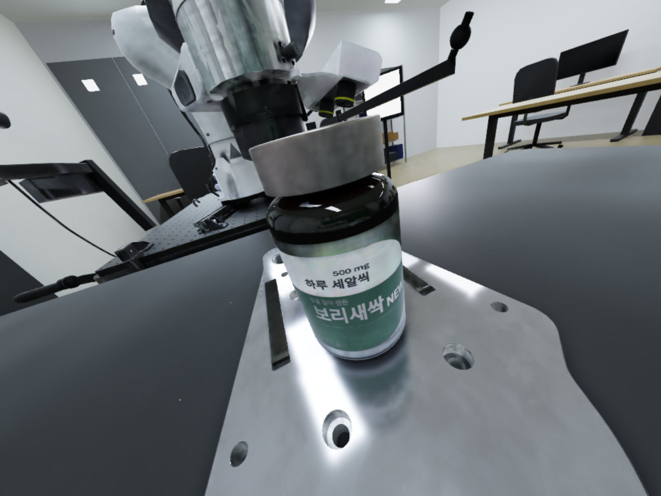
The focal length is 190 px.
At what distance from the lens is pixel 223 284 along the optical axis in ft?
0.856

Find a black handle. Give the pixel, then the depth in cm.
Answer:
[20, 298], 37.7 cm

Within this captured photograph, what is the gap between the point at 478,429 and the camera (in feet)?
0.257

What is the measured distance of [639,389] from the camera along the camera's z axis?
0.301 feet

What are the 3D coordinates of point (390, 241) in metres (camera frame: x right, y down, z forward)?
(0.025, -0.003, 0.081)

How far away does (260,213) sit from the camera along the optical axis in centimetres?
52.3

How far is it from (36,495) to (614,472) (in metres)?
0.271

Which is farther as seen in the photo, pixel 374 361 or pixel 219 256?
pixel 219 256

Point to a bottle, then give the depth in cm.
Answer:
[363,277], 8.0 cm

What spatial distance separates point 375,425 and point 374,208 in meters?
0.095

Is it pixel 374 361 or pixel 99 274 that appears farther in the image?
pixel 99 274

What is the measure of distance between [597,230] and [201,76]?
0.390 metres

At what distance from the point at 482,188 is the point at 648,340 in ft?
0.966

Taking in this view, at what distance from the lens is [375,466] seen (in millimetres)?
77

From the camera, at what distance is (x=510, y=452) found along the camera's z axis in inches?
2.82

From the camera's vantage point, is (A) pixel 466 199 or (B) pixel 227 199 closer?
(A) pixel 466 199

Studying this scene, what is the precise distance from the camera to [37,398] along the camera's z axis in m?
0.170

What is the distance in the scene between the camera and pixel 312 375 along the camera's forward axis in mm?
112

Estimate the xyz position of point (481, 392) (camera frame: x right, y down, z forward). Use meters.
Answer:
(0.068, 0.065, 0.088)
